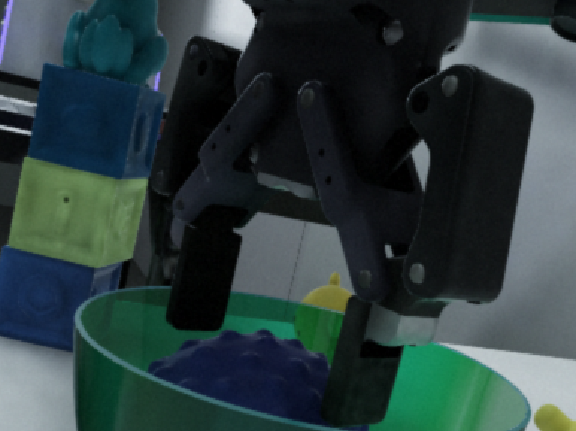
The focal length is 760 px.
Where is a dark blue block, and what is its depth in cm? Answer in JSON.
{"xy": [118, 148], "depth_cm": 42.9}
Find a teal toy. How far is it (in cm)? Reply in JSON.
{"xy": [124, 42], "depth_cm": 41.9}
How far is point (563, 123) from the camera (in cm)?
109.7
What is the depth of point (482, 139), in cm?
19.0
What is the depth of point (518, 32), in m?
1.229
